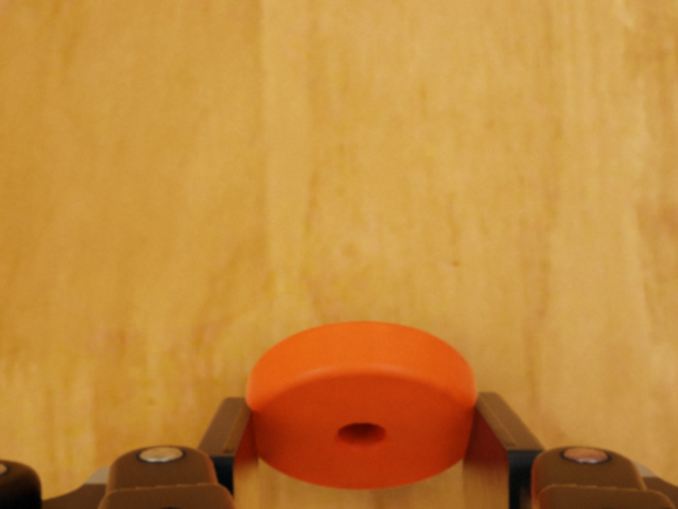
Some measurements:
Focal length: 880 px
From the look of it, the spot at 620,202 is 18.4 centimeters from the camera.
Measured from the camera, the spot at 226,400 is 14.0 centimeters away.
From the camera's viewpoint, the closer of the spot at 607,168 and the spot at 37,506 is the spot at 37,506.
The spot at 37,506 and the spot at 78,419 are 8.3 centimeters apart.
